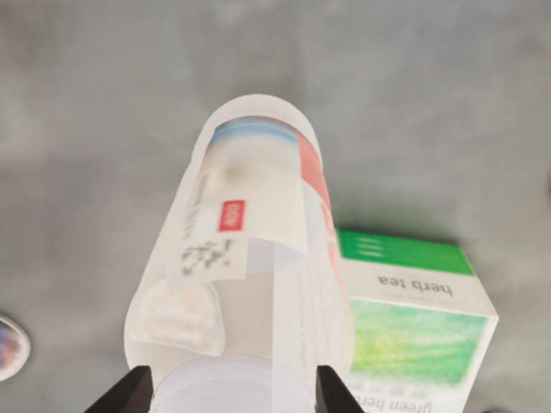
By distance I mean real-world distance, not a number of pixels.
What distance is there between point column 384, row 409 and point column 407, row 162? approximately 14.0 cm
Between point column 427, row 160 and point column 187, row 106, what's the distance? approximately 14.1 cm
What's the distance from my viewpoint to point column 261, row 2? approximately 28.3 cm
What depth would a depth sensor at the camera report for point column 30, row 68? approximately 29.9 cm
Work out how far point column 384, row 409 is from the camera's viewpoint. approximately 30.4 cm
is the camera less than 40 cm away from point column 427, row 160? yes
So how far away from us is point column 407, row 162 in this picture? approximately 31.9 cm
